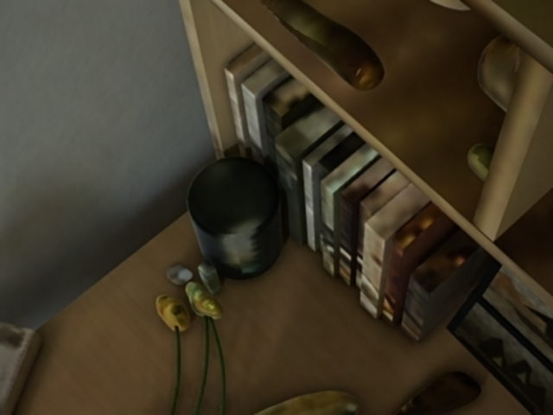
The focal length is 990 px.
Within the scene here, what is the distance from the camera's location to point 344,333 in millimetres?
1255

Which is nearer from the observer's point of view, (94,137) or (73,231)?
(94,137)

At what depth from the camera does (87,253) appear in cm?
141.6

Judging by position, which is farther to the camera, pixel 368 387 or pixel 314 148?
pixel 368 387

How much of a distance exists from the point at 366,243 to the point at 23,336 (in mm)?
462

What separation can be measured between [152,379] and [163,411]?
0.144 feet

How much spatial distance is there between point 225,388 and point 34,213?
0.33m

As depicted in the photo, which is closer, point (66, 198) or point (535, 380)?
point (535, 380)

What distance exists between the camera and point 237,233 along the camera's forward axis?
116.0cm

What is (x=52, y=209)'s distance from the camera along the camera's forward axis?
126.4 cm

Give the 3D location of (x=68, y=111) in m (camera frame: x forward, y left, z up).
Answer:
(1.142, 0.241, 0.111)

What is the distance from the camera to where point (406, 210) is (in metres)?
1.05

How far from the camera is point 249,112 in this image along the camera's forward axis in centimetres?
112.8

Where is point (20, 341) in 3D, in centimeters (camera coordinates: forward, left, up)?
(123.7, 32.1, -16.9)

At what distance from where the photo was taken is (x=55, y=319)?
1.28m

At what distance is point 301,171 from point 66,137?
0.939 feet

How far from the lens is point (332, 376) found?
123.2 centimetres
